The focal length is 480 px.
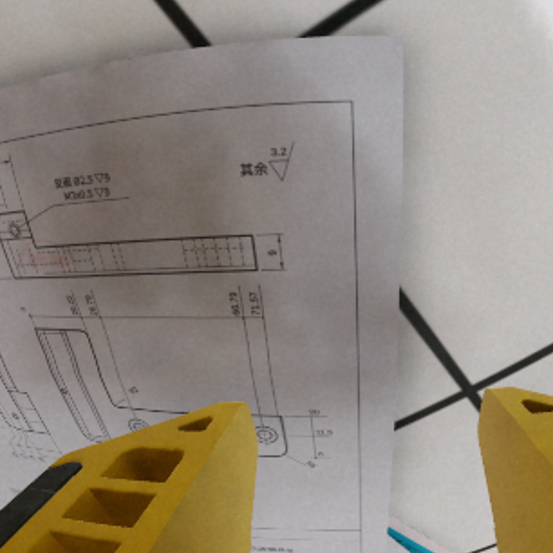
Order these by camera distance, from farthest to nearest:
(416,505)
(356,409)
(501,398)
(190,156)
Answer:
(416,505)
(356,409)
(190,156)
(501,398)

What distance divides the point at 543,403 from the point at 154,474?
2.68 inches

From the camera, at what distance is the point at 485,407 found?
3.26 inches

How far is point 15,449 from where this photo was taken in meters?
0.17

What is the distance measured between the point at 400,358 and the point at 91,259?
3.34 inches

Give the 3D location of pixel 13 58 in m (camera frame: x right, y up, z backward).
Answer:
(-0.065, 0.051, -0.095)

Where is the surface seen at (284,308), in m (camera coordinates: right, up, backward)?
(0.002, -0.008, -0.115)

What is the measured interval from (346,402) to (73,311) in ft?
0.26

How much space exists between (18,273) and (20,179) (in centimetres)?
2.9

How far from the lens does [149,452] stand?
7.2 centimetres

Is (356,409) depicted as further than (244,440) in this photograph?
Yes

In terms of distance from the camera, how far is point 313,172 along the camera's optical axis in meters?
0.10

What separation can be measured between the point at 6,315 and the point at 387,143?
0.12 meters

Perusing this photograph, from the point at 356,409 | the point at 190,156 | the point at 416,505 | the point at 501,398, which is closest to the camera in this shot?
the point at 501,398

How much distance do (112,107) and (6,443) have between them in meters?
0.15

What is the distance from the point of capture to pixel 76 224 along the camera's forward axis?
0.11 metres

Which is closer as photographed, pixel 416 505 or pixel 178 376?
pixel 178 376

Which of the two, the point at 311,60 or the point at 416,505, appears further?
the point at 416,505

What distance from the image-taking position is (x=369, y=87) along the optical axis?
8.5cm

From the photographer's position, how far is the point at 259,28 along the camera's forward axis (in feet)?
0.28

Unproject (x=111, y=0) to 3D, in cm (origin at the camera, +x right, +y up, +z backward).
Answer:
(-3.7, 5.8, -8.6)

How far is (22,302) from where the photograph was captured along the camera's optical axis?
127 millimetres

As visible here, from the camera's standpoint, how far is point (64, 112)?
0.10 m
